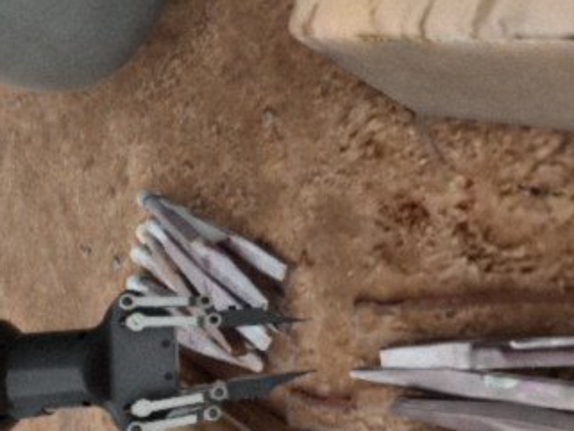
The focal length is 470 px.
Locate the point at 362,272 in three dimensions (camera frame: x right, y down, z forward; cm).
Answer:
(6.5, 5.0, 37.5)

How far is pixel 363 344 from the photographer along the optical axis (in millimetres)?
366

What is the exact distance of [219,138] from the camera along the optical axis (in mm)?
511

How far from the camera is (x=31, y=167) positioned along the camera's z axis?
2.877ft

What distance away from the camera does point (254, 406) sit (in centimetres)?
43.9

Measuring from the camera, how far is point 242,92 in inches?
19.43

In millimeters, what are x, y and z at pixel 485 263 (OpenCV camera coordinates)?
(140, 36, 310)

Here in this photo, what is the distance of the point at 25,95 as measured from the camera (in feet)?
2.893

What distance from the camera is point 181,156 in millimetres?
551

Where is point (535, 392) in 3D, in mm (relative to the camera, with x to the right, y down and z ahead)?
(155, 110, 261)

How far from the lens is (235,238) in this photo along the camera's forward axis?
45.5cm

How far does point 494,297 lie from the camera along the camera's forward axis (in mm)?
302
